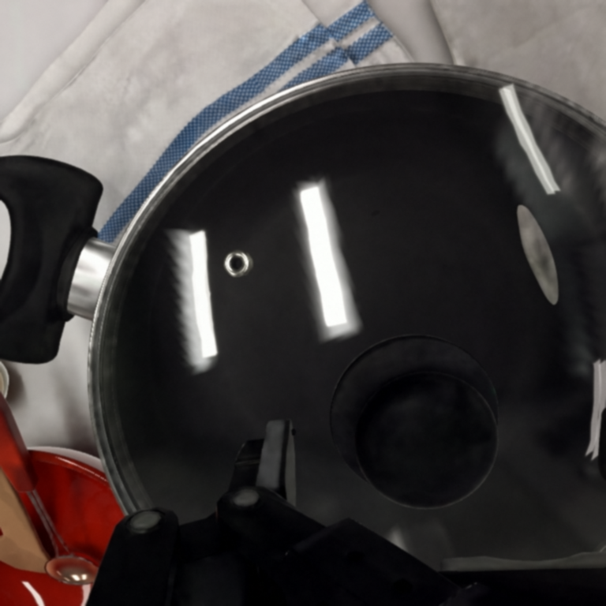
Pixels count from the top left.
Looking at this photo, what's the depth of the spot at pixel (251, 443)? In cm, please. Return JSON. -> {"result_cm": 14.0}
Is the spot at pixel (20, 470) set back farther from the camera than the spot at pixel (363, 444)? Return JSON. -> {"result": true}
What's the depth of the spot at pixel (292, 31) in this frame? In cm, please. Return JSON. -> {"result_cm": 28.1}
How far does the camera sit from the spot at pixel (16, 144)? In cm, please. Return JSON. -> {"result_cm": 29.1}
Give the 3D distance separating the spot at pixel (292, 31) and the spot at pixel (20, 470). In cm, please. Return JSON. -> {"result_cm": 26.2}
